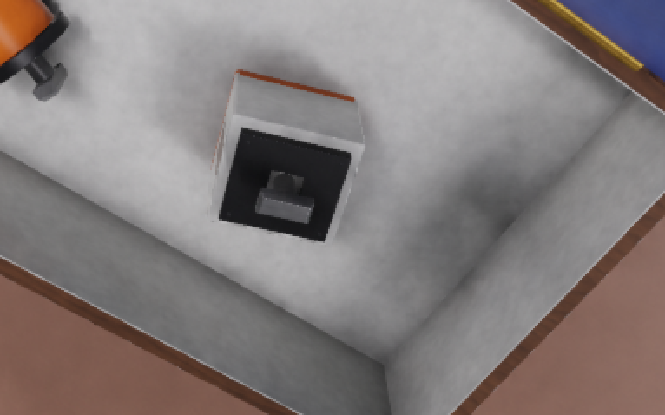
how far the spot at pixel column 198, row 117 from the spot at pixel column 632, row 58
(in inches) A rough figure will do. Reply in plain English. The vector from the spot at pixel column 198, row 117 to the spot at pixel column 632, row 58 has a length of 6 inches.
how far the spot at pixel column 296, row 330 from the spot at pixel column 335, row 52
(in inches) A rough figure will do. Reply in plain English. The vector from the spot at pixel column 296, row 330 to the spot at pixel column 335, row 52 has a length of 5 inches.
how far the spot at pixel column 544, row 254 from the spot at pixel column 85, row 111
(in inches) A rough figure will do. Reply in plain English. The vector from the spot at pixel column 544, row 254 to the spot at pixel column 85, row 111 has a length of 7 inches.
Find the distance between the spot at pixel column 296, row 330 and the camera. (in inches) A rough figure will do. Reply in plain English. The depth of the spot at pixel column 296, row 330 is 17 inches.
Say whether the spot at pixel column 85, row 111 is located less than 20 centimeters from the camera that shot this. nope
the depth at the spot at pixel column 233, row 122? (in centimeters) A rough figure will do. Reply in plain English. The spot at pixel column 233, row 122 is at a depth of 35 centimeters.
